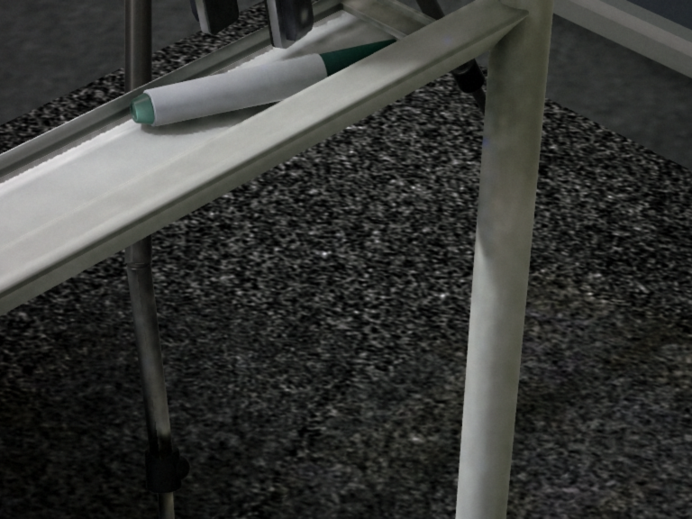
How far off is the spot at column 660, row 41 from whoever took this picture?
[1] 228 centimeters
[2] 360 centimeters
1
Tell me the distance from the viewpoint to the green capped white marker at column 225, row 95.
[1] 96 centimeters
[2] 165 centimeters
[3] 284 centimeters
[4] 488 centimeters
1
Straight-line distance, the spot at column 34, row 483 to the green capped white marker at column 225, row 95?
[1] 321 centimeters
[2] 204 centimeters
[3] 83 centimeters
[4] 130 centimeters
3
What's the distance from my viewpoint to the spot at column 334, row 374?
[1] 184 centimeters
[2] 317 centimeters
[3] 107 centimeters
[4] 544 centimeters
1
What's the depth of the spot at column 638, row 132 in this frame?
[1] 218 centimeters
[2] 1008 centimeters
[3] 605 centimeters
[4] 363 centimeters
1
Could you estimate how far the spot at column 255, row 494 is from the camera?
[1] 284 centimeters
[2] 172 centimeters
2
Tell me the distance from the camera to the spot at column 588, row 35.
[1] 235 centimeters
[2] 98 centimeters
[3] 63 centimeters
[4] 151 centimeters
1
